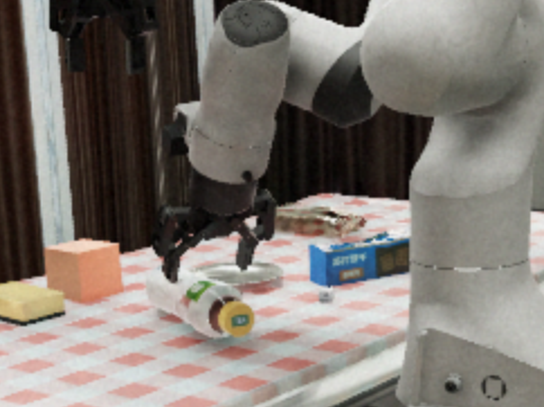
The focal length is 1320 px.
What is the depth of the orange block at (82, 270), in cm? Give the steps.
True span ~ 10.0 cm
Endpoints: (47, 275), (121, 266)
Apparent span = sqrt((121 - 47)**2 + (275 - 266)**2) = 75 px
Depth = focal length * true span / apparent span = 1320 * 10.0 / 75 = 176.0 cm
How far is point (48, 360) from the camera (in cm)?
150.7
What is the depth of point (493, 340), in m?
1.188
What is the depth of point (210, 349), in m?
1.517
